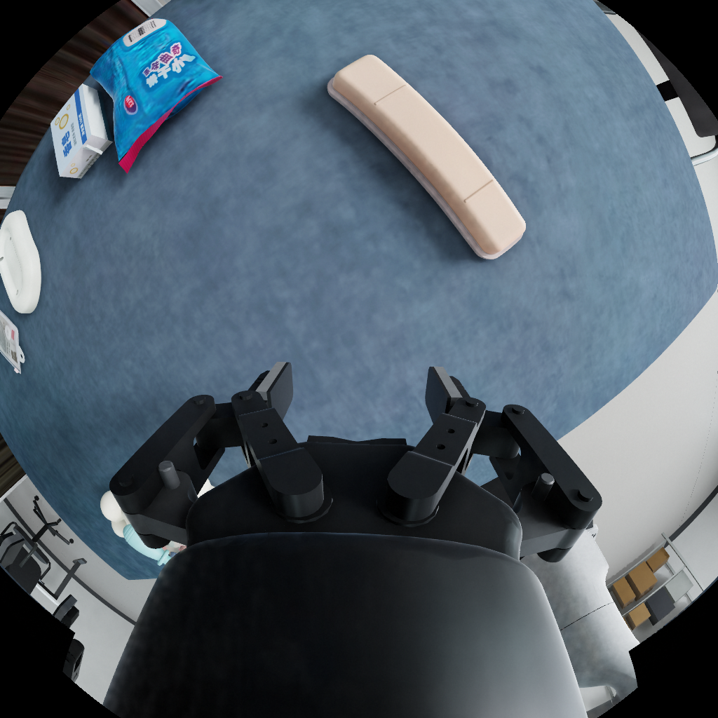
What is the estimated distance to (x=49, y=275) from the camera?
0.710ft

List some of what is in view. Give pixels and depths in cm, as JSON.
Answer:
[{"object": "clear zip pouch", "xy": [23, 358], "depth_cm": 24.9}, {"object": "beige long case", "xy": [482, 210], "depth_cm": 18.4}, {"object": "white oval soap dish", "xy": [30, 290], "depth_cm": 20.5}, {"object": "blue snack bag", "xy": [149, 104], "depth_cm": 14.2}]

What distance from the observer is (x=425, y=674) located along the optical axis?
0.55 inches

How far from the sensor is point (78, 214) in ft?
0.643

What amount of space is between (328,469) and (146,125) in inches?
12.22

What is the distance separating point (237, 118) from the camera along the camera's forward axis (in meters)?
0.178

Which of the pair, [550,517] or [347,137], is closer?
[550,517]

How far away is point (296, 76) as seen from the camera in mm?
166

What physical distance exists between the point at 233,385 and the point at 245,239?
0.426ft

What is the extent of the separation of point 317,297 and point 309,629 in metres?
0.226

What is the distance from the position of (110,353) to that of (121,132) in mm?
231

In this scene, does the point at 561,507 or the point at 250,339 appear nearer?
the point at 561,507

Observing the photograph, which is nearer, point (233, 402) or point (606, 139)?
point (233, 402)

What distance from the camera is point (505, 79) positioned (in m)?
0.158

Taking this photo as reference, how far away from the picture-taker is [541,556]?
6.4cm

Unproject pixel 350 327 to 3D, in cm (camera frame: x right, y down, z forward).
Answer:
(-0.6, -2.6, 23.8)

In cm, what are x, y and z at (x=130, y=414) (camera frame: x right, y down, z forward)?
(-26.8, 6.5, 27.3)

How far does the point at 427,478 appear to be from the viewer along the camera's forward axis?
61 millimetres
